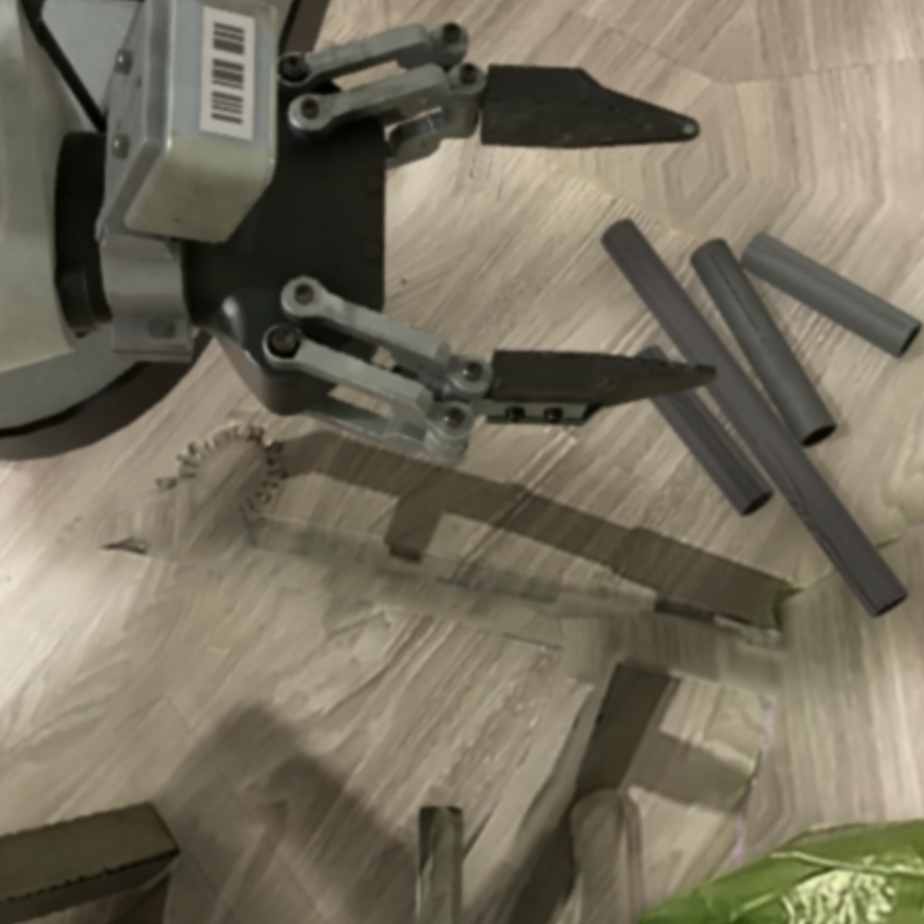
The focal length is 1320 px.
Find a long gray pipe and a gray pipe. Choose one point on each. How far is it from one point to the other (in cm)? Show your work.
Long gray pipe: pixel (870, 563), depth ≈ 80.4 cm
Gray pipe: pixel (765, 351), depth ≈ 86.5 cm
Offset across the image ≈ 14.4 cm
Depth offset = 86.5 - 80.4 = 6.1 cm
Straight-line distance = √(offset across the image² + depth offset²) = √(14.4² + 6.1²) = 15.6 cm
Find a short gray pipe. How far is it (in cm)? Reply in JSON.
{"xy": [729, 471], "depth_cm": 84.4}
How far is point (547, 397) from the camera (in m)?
0.331
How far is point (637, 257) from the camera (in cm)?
90.9
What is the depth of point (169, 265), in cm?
31.7
